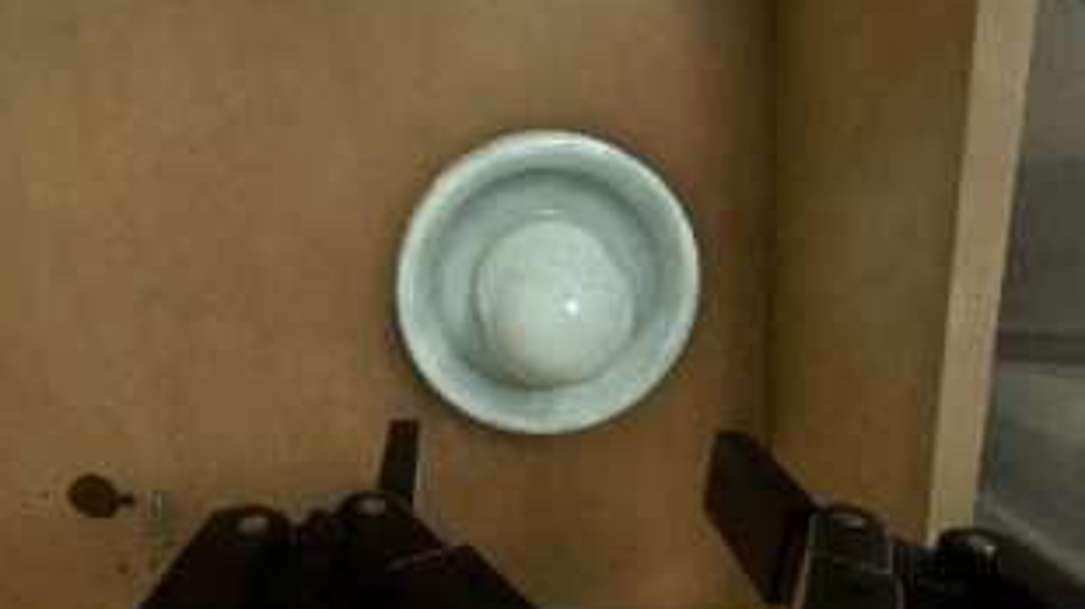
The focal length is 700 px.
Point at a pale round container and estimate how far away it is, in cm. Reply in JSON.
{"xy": [589, 313], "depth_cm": 18.6}
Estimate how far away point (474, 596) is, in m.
0.088
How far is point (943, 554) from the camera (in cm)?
11.6
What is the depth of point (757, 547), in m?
0.139
